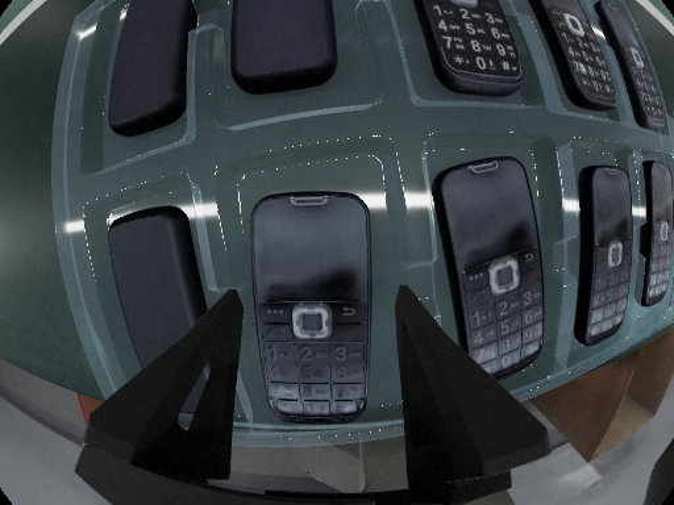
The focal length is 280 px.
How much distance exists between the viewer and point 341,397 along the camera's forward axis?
0.423 ft

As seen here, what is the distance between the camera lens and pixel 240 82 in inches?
4.31

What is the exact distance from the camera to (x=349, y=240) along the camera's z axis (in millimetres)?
119

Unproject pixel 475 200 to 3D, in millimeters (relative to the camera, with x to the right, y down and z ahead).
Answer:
(63, -24, 117)

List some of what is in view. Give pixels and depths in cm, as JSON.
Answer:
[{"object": "black keypad phone", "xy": [586, 51], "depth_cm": 10.1}]

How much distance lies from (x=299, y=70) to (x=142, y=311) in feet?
0.464

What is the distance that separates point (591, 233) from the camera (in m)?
0.120

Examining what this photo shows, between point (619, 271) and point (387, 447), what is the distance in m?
0.356

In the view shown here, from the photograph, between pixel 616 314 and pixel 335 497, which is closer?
pixel 335 497

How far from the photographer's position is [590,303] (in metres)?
0.124

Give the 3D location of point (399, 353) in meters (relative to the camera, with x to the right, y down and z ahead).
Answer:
(0.025, 0.040, 0.105)

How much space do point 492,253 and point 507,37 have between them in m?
0.120

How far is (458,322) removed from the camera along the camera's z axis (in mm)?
129

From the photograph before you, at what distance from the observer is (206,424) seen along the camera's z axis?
8.8 centimetres

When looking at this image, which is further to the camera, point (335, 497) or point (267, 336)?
point (267, 336)

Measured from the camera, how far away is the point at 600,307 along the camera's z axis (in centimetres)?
12.4

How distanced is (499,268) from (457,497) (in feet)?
0.334
